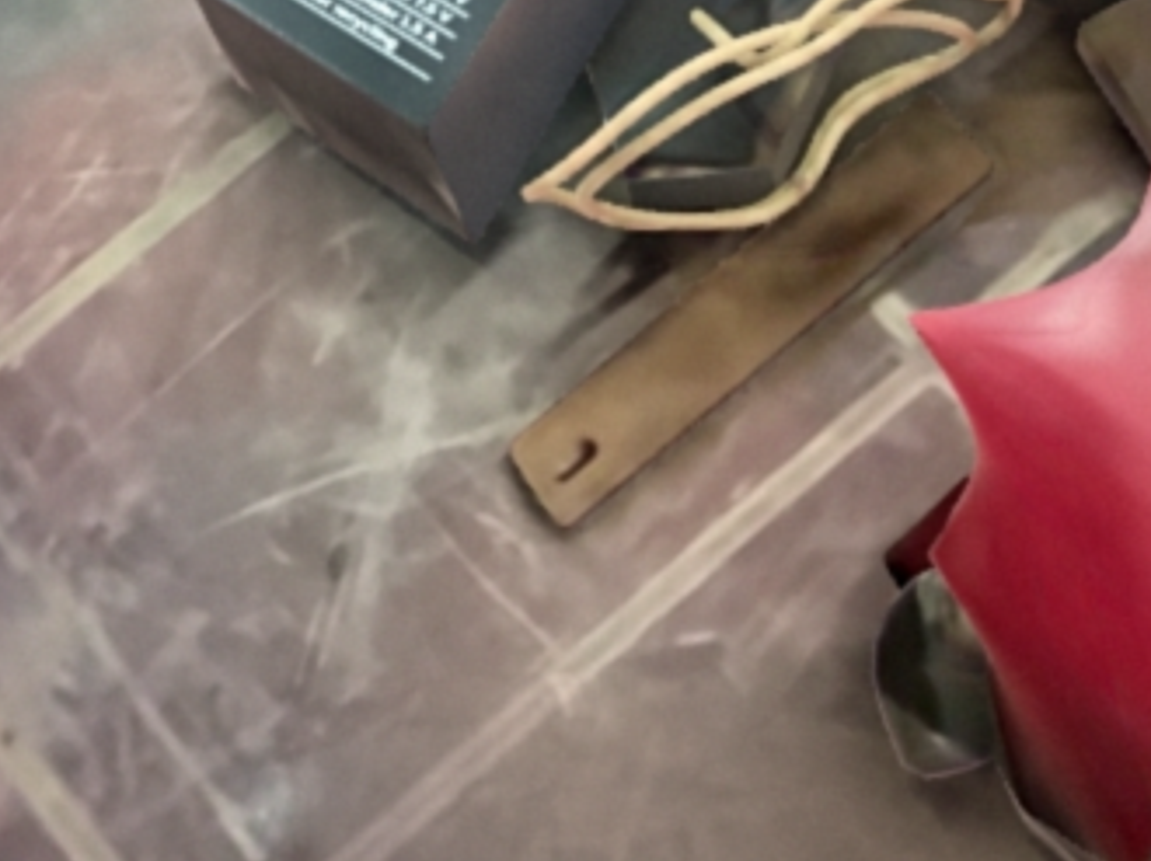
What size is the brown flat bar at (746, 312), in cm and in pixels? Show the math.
True size: about 12.5 cm
Edge pixels: (534, 492), (963, 129)
Apparent size = sqrt((963 - 534)^2 + (492 - 129)^2) = 562 px
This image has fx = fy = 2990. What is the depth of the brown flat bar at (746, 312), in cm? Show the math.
Depth = focal length * true size / apparent size = 2990 * 12.5 / 562 = 66.5 cm
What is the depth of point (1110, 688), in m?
0.532
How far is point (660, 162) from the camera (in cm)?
65.3
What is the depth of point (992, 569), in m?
0.539
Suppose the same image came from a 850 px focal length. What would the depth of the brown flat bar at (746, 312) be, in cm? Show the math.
Depth = focal length * true size / apparent size = 850 * 12.5 / 562 = 18.9 cm
